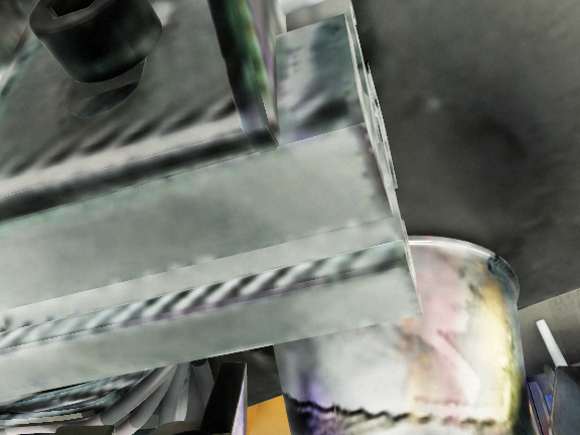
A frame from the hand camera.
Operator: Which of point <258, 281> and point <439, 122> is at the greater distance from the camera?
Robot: point <439, 122>
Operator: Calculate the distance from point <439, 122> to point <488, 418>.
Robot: 68mm
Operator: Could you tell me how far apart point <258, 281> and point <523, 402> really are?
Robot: 99mm
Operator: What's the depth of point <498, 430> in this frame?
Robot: 124mm
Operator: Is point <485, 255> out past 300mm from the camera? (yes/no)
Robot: no
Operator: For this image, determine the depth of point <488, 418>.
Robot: 124mm
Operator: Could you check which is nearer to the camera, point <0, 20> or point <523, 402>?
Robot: point <0, 20>
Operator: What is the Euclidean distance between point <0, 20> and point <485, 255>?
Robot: 124mm
